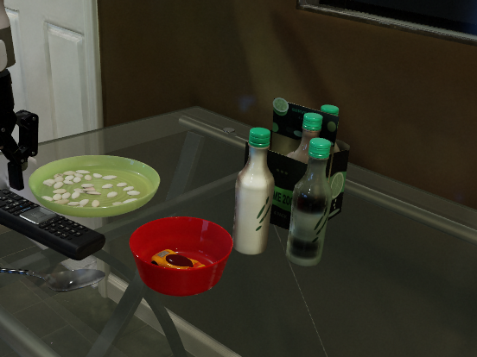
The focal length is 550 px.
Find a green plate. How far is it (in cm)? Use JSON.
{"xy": [141, 178], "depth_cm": 88.3}
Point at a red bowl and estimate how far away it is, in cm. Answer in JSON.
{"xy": [215, 245], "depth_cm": 69.0}
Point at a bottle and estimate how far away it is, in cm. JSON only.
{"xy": [316, 210], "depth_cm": 66.9}
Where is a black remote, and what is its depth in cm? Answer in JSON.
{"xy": [71, 244], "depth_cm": 66.0}
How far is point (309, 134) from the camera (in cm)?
73.2
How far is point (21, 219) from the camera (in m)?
0.697
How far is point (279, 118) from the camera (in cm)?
79.9
